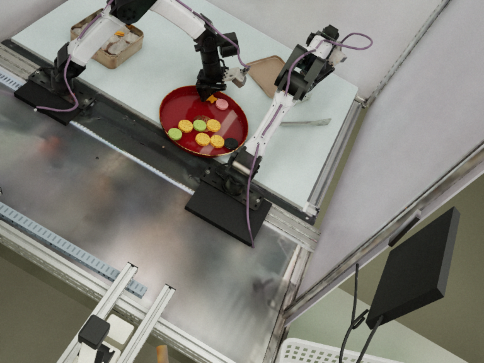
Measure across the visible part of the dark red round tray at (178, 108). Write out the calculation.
Actual size ≈ 30.5 cm
Edge pixels: (158, 111), (248, 133)
Size in pixels = √((248 - 158)² + (133 - 111)²) = 93 px
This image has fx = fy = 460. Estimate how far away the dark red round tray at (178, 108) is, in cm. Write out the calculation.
Depth = focal length × actual size / size in pixels = 460 × 30.5 / 93 = 150.9 cm
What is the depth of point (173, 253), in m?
1.240
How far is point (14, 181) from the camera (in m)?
1.217
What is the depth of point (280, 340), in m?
1.205
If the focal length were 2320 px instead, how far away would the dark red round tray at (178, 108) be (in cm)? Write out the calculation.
Depth = focal length × actual size / size in pixels = 2320 × 30.5 / 93 = 760.9 cm
